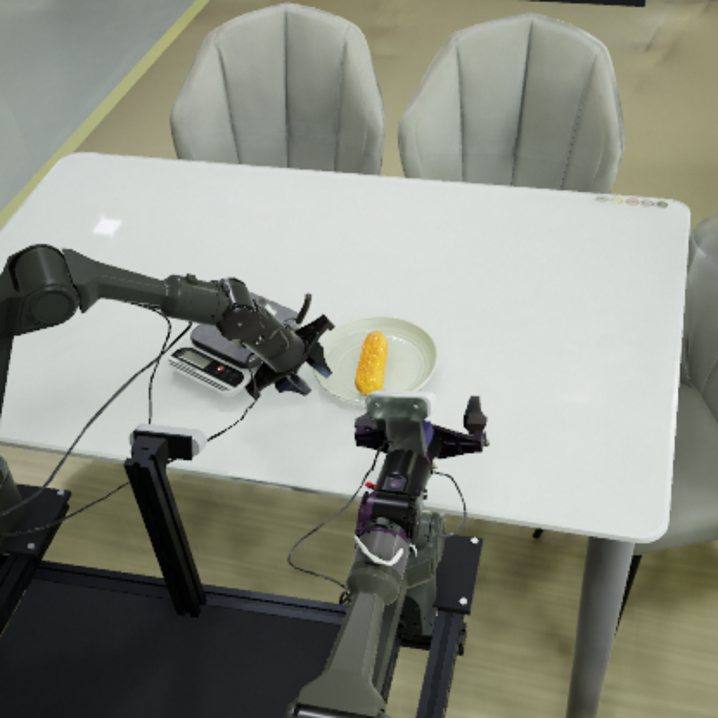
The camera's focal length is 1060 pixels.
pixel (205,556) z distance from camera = 234 centimetres
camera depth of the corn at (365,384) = 159 centimetres
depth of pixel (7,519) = 147 centimetres
